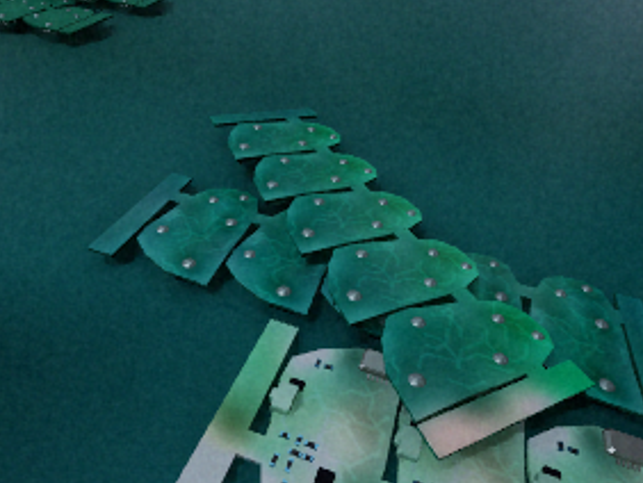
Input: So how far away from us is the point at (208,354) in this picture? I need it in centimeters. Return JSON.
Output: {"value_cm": 7.6}
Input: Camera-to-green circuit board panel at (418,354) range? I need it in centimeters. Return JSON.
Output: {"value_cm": 7.3}
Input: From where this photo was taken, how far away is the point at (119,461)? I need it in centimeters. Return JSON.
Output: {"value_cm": 5.8}
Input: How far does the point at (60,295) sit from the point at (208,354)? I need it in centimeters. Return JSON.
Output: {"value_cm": 3.3}
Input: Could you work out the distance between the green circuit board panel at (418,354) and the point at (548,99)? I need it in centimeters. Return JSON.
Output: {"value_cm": 18.5}
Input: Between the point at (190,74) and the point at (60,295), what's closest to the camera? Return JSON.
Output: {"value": "point at (60,295)"}
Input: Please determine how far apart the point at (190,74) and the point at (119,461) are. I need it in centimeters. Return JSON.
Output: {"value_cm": 16.1}
